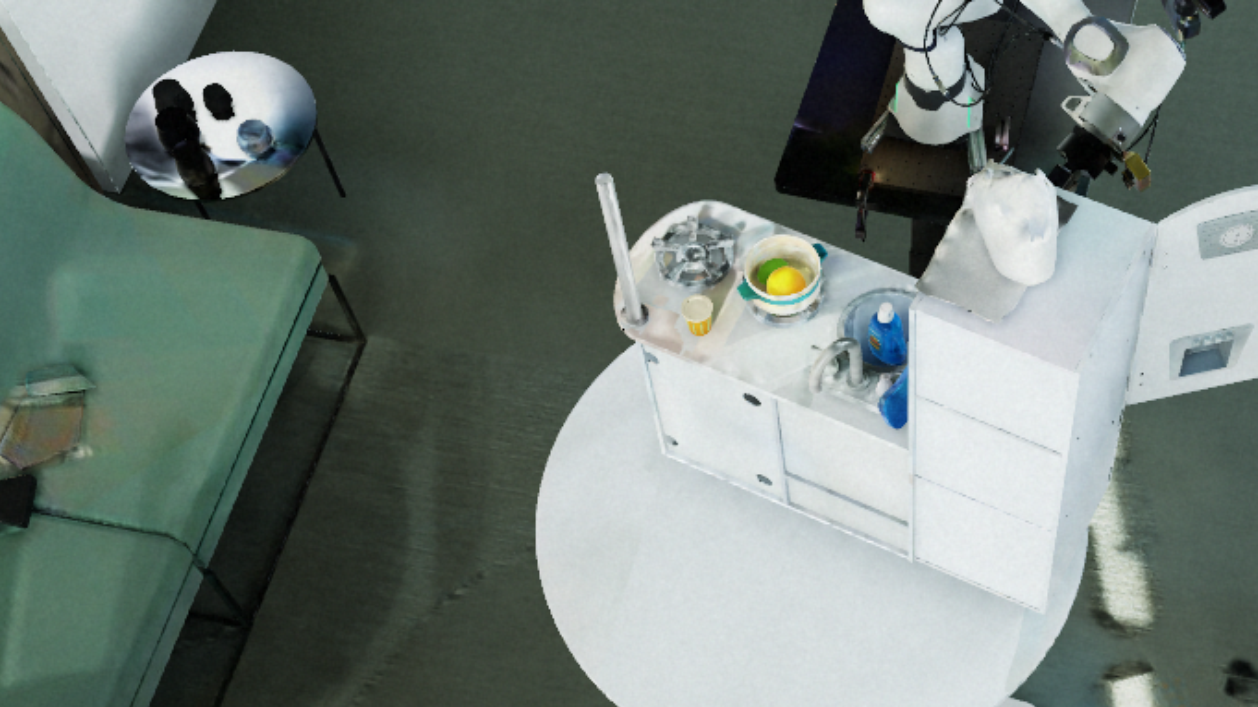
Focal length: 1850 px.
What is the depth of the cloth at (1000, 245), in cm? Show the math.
Physical span ≈ 22.0 cm
Edge pixels: (968, 310), (1039, 170)
Apparent span = √((1039 - 968)² + (310 - 170)²) = 157 px
Distance from the camera = focal length · physical span / apparent span = 1850 · 22.0 / 157 = 259.2 cm
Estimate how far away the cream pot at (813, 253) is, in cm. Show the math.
Physical span ≈ 13.6 cm
Edge pixels: (772, 313), (792, 236)
Apparent span = √((792 - 772)² + (313 - 236)²) = 80 px
Distance from the camera = focal length · physical span / apparent span = 1850 · 13.6 / 80 = 314.5 cm
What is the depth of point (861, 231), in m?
3.637
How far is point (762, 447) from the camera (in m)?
3.160
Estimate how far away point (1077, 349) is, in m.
2.540
